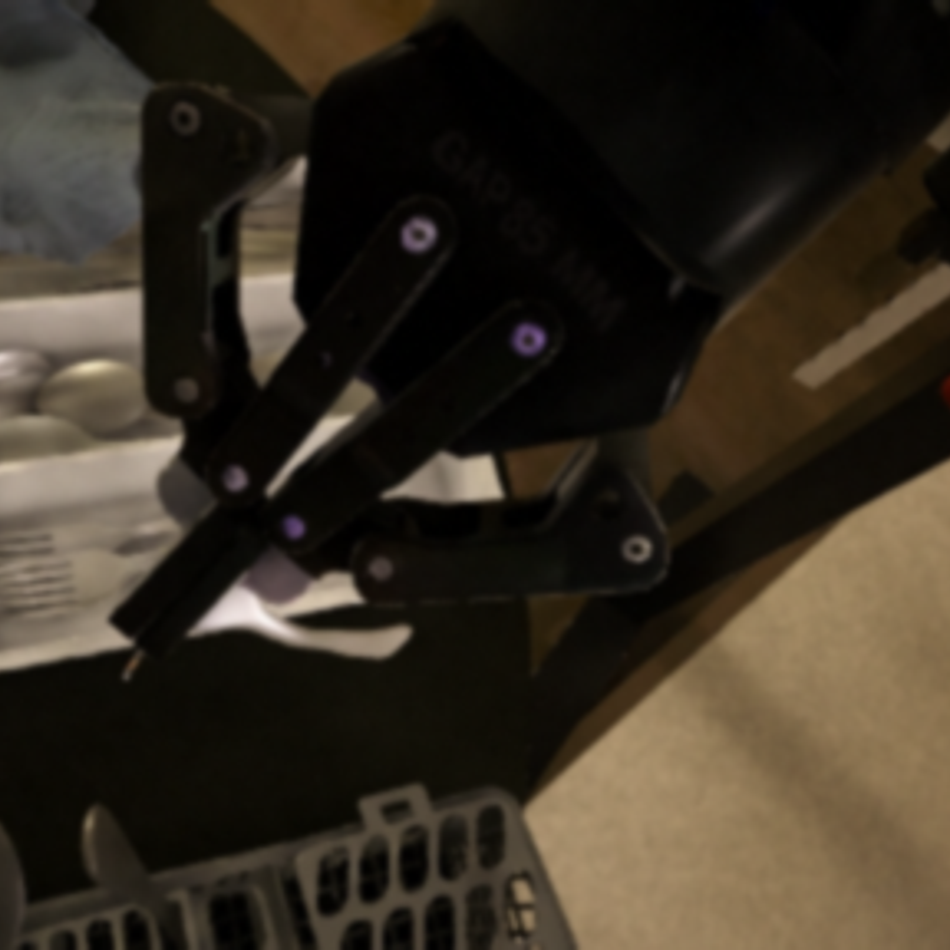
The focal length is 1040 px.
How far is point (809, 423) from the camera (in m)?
1.606
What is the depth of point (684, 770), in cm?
134.1
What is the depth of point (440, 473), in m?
0.607
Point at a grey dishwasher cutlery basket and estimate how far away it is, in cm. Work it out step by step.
Location: (354, 839)
Opposite edges: (188, 867), (544, 867)
Apparent size = 544 - 188 = 356 px
Physical size: about 13.5 cm
Depth = focal length * physical size / apparent size = 1040 * 13.5 / 356 = 39.4 cm
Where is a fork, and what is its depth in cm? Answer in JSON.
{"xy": [94, 578], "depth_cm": 53.7}
